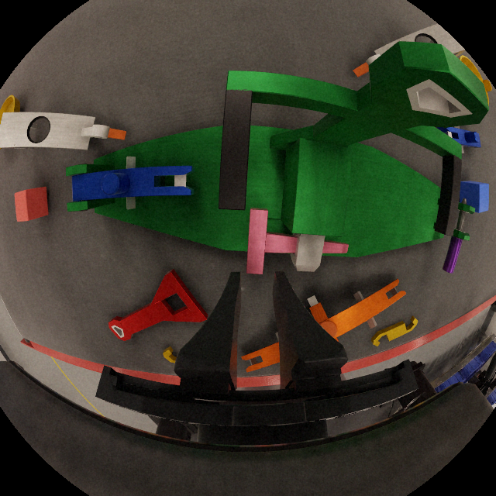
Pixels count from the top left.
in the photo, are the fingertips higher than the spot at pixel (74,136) no
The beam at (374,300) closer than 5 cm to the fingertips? no
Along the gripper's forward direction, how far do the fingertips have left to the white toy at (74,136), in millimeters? 61 mm
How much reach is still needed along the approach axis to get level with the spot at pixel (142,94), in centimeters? 10.1 cm
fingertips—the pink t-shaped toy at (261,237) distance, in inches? 1.2 in
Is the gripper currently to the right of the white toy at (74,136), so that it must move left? yes
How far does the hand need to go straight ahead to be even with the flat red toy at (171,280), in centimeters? 2.7 cm
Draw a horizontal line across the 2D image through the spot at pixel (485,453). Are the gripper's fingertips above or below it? above
